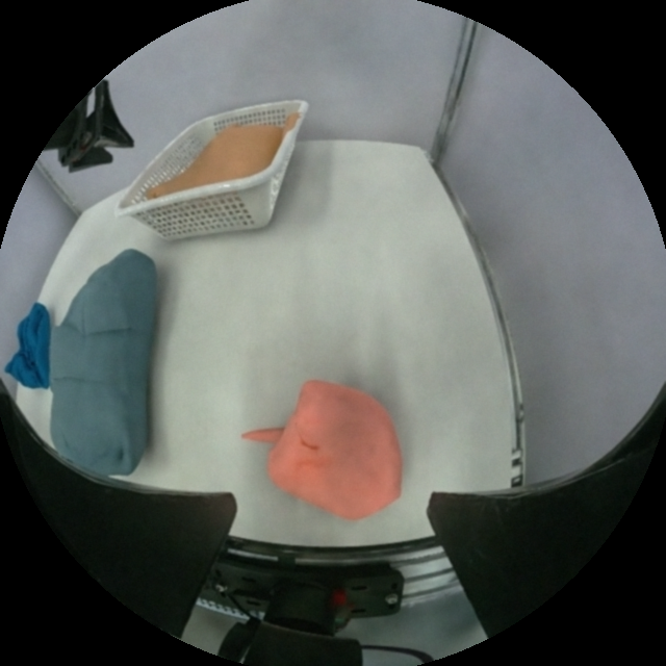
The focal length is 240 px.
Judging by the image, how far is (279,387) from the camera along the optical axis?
0.230 meters

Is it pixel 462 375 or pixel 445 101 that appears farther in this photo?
pixel 445 101

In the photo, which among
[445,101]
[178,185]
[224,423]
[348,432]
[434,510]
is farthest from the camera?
[445,101]

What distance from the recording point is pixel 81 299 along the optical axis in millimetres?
162

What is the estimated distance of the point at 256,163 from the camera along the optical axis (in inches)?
10.24

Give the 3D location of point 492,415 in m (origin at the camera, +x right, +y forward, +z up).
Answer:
(0.181, 0.214, -0.094)

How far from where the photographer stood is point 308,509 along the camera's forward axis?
0.186 m

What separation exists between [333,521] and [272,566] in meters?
0.091

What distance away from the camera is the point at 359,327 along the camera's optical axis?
252 millimetres

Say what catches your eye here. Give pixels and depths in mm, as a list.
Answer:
- white laundry basket [264, 185]: 223 mm

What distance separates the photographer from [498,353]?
239 millimetres

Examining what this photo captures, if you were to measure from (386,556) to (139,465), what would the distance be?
0.997 ft

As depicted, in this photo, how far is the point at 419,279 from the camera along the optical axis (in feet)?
0.898

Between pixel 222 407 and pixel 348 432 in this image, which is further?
pixel 222 407

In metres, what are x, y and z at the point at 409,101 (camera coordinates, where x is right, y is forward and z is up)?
(0.169, 0.323, 0.513)

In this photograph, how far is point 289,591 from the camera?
117 mm

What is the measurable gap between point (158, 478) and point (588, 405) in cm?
50.5

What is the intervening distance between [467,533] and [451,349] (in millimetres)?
219
